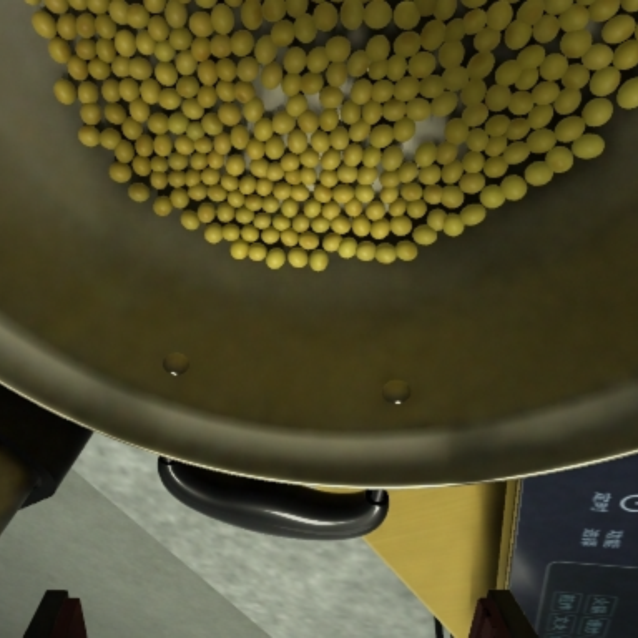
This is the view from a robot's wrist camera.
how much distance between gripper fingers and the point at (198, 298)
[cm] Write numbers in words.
nine centimetres
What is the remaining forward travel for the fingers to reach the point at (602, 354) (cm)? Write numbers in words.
two centimetres
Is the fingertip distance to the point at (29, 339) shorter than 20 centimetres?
yes
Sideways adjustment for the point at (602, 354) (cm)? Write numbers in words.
eight centimetres to the right
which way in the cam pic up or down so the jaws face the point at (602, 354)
up
